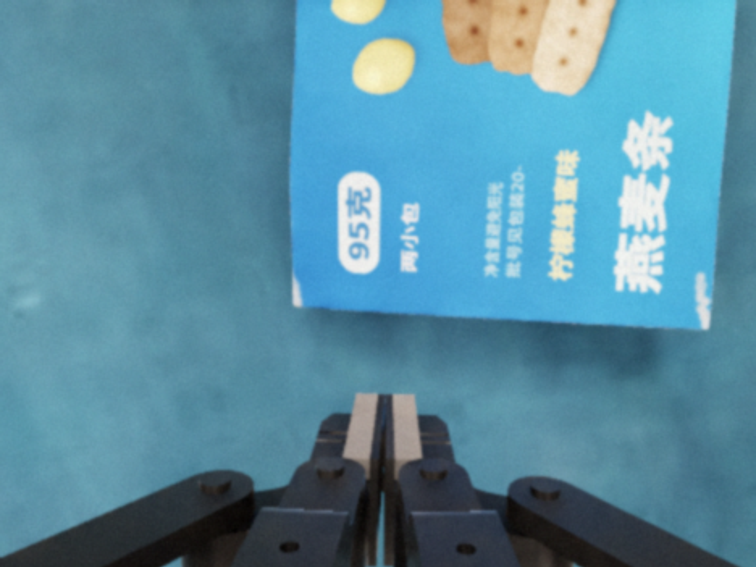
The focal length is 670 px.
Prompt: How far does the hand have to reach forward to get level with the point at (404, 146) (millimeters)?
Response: ~16 millimeters

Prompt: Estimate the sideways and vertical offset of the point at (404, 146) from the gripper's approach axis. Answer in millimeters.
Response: right 5 millimeters and up 66 millimeters

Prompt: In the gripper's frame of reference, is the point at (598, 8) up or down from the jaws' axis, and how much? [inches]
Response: up 4 inches

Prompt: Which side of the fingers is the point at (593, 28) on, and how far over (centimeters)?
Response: right 5 centimeters

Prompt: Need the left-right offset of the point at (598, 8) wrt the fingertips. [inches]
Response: right 2 inches

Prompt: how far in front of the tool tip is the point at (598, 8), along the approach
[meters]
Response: ~0.02 meters

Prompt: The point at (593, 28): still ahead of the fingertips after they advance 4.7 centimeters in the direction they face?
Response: no

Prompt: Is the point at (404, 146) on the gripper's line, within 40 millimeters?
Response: no

